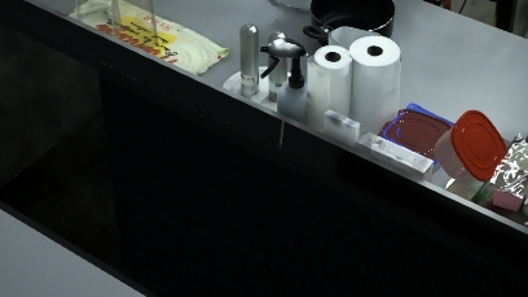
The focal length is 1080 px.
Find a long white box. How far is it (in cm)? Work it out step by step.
Location: (418, 165)
Edge pixels: (358, 138), (432, 172)
Size in pixels = sqrt((432 - 358)^2 + (172 - 138)^2) = 81 px
Actual size ≈ 19.5 cm
Distance from the camera = focal length * actual size / size in pixels = 1080 * 19.5 / 81 = 260.0 cm
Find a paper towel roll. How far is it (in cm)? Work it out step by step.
Location: (374, 108)
Edge pixels: (359, 29), (385, 124)
Size in pixels = sqrt((385 - 359)^2 + (124 - 29)^2) = 98 px
Actual size ≈ 24.7 cm
Distance from the camera = focal length * actual size / size in pixels = 1080 * 24.7 / 98 = 272.2 cm
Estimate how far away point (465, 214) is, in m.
2.515
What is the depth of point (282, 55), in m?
2.664
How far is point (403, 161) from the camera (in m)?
2.585
